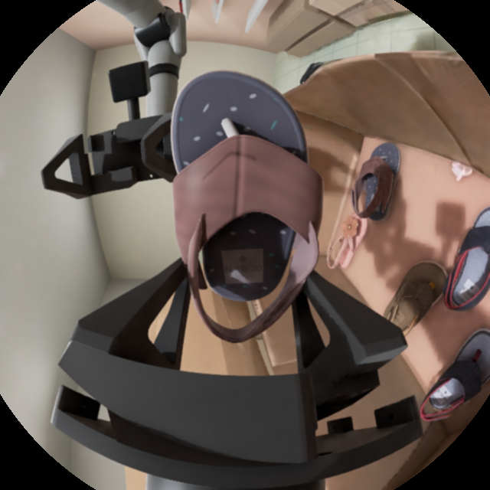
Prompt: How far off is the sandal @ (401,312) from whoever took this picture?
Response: I'd say 0.217 metres.

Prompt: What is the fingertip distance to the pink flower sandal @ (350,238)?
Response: The fingertips are 0.291 metres from the pink flower sandal @ (350,238).

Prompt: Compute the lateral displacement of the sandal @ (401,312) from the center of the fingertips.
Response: From here, 0.234 metres to the right.

